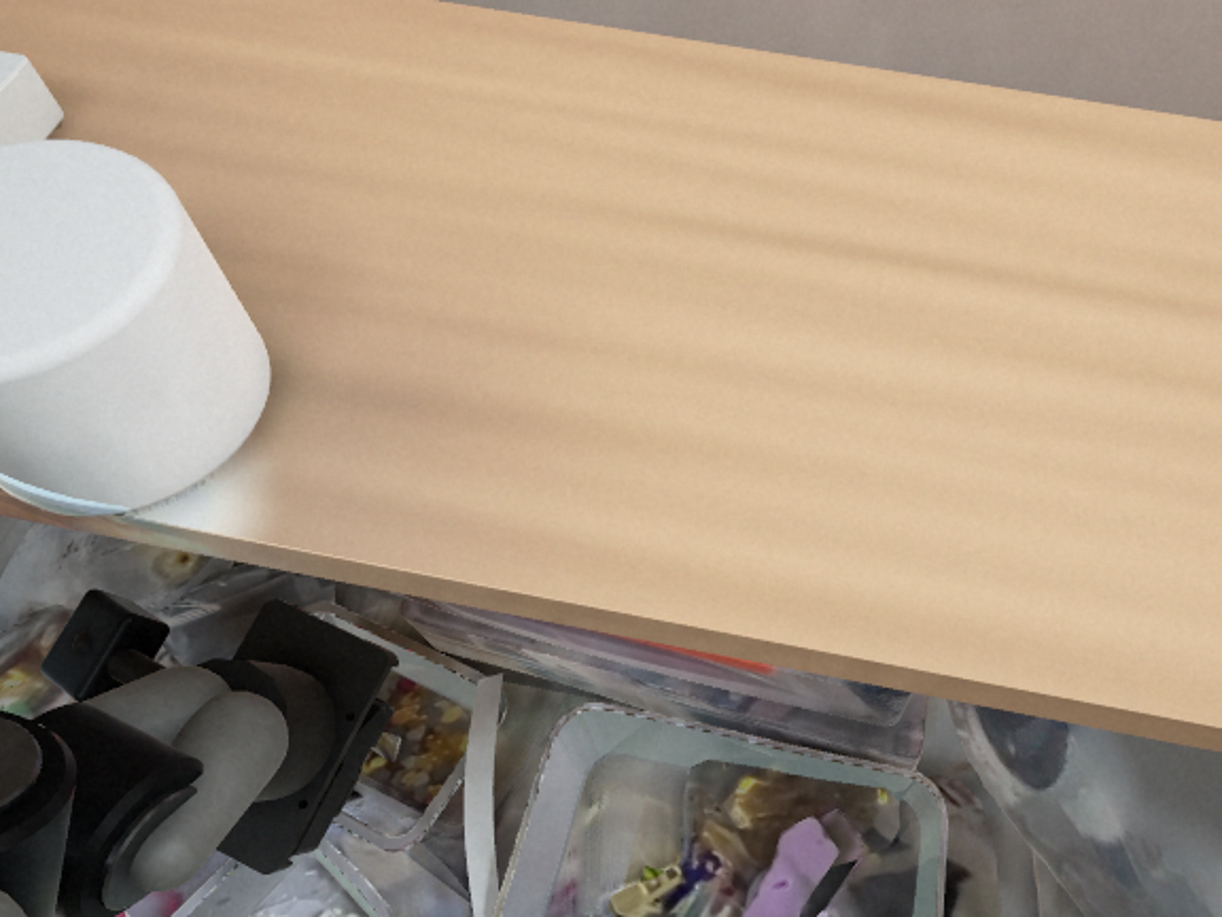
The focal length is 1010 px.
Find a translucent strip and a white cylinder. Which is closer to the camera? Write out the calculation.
Translucent strip: pixel (480, 765), depth ~ 49.6 cm
White cylinder: pixel (73, 406), depth ~ 21.6 cm
Depths: 21.6 < 49.6
Closer: white cylinder
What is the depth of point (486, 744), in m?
0.506
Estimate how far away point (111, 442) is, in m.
0.229
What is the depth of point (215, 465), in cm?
25.6
